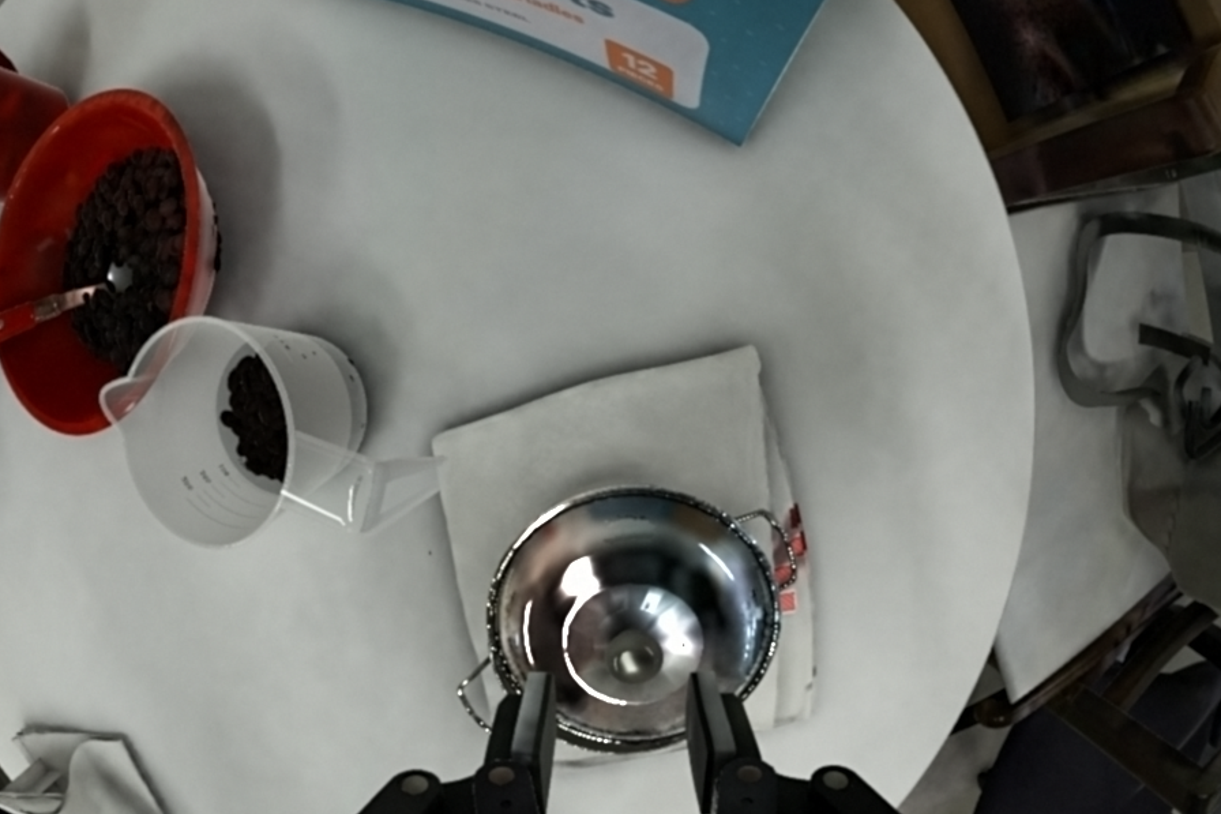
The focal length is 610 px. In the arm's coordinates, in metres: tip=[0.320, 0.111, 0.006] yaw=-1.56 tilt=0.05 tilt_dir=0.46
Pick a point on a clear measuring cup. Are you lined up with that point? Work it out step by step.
Clear measuring cup: at (184, 387)
Where the gripper would land: (620, 675)
Offset right in the picture ≈ -0.179 m
Offset up in the picture ≈ 0.087 m
Picture right, in the arm's axes = (cos(yaw), sin(yaw)) = (cos(-1.56), sin(-1.56)) = (0.011, -1.000)
Picture up, in the arm's axes = (-sin(yaw), cos(yaw)) = (1.000, 0.011)
Move = offset right × picture right + offset up × picture up = -0.179 × (0.011, -1.000) + 0.087 × (1.000, 0.011) = (0.085, 0.180) m
Goal = tip + move = (0.320, 0.111) + (0.085, 0.180) = (0.405, 0.291) m
Length of the move = √(0.085² + 0.180²) = 0.199 m
Lined up (within 0.02 m)? 0.199 ≥ 0.02, so no
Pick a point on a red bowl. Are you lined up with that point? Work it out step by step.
Red bowl: at (67, 156)
Where the gripper would land: (620, 675)
Offset right in the picture ≈ -0.276 m
Offset up in the picture ≈ 0.215 m
Picture right, in the arm's axes = (cos(yaw), sin(yaw)) = (cos(-1.56), sin(-1.56)) = (0.011, -1.000)
Picture up, in the arm's axes = (-sin(yaw), cos(yaw)) = (1.000, 0.011)
Move = offset right × picture right + offset up × picture up = -0.276 × (0.011, -1.000) + 0.215 × (1.000, 0.011) = (0.212, 0.278) m
Goal = tip + move = (0.320, 0.111) + (0.212, 0.278) = (0.532, 0.389) m
Length of the move = √(0.212² + 0.278²) = 0.350 m
Lined up (within 0.02 m)? 0.350 ≥ 0.02, so no
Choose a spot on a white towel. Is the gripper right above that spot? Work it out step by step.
White towel: at (100, 787)
Where the gripper would land: (620, 675)
Offset right in the picture ≈ -0.377 m
Offset up in the picture ≈ -0.188 m
Picture right, in the arm's axes = (cos(yaw), sin(yaw)) = (cos(-1.56), sin(-1.56)) = (0.011, -1.000)
Picture up, in the arm's axes = (-sin(yaw), cos(yaw)) = (1.000, 0.011)
Move = offset right × picture right + offset up × picture up = -0.377 × (0.011, -1.000) + (-0.188) × (1.000, 0.011) = (-0.192, 0.375) m
Goal = tip + move = (0.320, 0.111) + (-0.192, 0.375) = (0.128, 0.486) m
Length of the move = √((-0.192)² + 0.375²) = 0.421 m
Lined up (within 0.02 m)? 0.421 ≥ 0.02, so no
